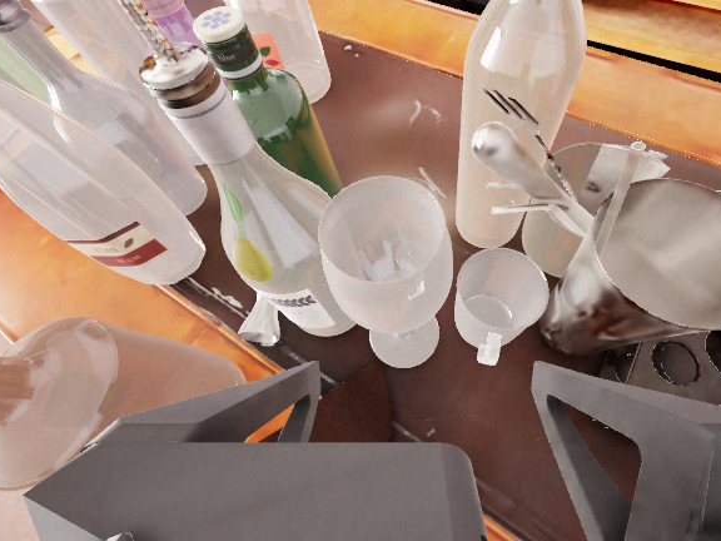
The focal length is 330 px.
I need to know: is the clear stemmed wine glass located at <364, 229> over 31cm from the camera? (Y/N) Answer: N.
The steel mixing tin located at <671, 263> — depth (cm)? Answer: 20.7
Under 60cm from the camera, pixel <412, 157>? (Y/N) Answer: Y.
Find the distance between pixel <696, 276> and the camera. Measure in cm. Answer: 19.0
the depth at pixel <351, 425> (cm)? Answer: 30.3
camera to pixel <685, 291> longer than camera to pixel <14, 219>? (Y/N) Answer: N.
Determine whether pixel <352, 28> or pixel <644, 376> is closer to the camera. Answer: pixel <644, 376>
